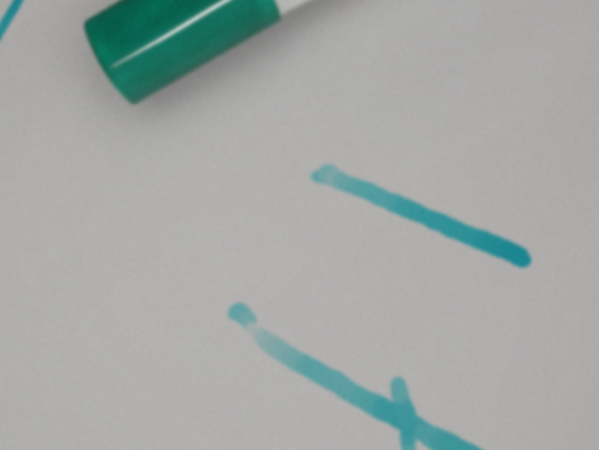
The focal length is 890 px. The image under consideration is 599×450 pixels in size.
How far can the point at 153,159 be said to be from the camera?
174mm

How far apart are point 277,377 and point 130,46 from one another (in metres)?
0.067

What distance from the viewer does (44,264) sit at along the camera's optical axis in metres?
0.172

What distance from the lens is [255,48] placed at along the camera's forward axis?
0.582ft

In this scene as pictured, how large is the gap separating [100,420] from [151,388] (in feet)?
0.036

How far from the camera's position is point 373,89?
6.66 inches

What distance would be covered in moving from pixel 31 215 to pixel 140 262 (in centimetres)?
2.7

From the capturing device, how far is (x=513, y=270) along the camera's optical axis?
0.503 ft

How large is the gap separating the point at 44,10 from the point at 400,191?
3.58 inches

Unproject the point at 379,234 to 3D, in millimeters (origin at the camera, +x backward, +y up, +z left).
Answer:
(-160, -2, -14)

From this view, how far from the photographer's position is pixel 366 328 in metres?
0.155

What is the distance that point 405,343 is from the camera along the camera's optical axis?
153 mm

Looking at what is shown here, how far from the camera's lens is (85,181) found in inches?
6.92

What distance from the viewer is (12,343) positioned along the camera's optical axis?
0.549ft

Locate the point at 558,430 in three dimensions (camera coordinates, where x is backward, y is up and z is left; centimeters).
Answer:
(-14.4, -3.2, -3.9)

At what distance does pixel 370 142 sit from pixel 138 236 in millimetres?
47

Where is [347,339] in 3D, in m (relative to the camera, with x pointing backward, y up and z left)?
(-0.155, -0.020, -0.008)
